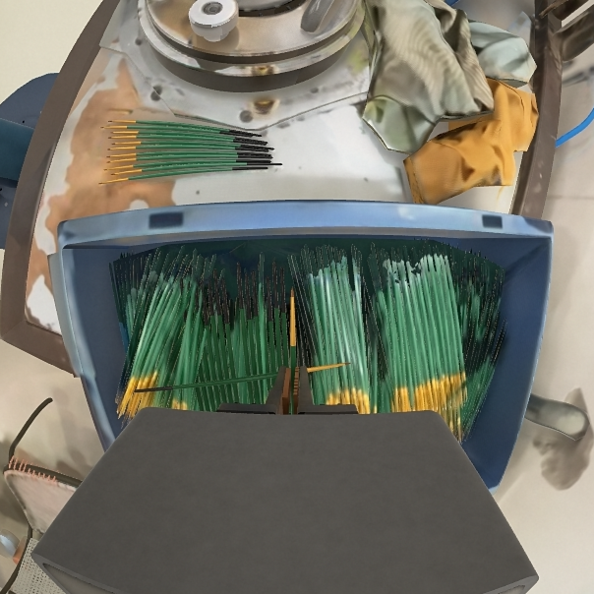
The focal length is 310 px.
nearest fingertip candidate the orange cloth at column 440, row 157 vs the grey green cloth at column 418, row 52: The orange cloth
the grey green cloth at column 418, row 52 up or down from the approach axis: Up
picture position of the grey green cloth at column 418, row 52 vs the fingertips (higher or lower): Higher
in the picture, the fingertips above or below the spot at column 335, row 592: Above
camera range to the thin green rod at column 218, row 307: 9 in
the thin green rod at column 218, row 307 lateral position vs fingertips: 2 in to the left
